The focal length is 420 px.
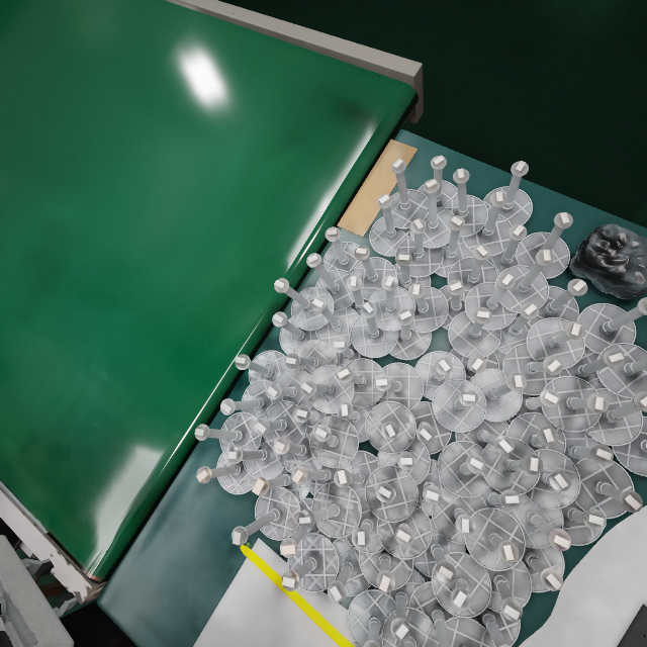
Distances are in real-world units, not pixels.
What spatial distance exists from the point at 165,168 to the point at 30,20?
2.693 feet

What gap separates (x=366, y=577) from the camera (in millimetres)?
744

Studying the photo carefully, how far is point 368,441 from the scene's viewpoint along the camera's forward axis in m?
0.810

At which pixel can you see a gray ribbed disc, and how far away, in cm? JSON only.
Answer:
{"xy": [418, 451], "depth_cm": 77.8}

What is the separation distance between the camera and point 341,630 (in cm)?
73.5

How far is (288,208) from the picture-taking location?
0.955 meters

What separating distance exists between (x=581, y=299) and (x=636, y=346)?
4.59 inches

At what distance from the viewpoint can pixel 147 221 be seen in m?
1.034

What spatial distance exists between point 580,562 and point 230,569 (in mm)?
612

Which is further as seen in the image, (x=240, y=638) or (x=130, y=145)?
(x=130, y=145)

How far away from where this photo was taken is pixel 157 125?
1.102 metres

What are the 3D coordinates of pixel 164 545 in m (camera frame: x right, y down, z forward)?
(-0.320, 0.447, 0.852)

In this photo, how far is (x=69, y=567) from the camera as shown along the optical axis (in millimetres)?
855

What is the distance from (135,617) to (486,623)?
0.654 m

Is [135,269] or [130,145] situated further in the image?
[130,145]

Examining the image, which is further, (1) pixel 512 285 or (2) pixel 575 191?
(2) pixel 575 191

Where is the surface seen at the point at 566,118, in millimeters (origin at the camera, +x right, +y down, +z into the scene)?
(920, -775, 1603)

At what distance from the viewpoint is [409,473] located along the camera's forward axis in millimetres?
770
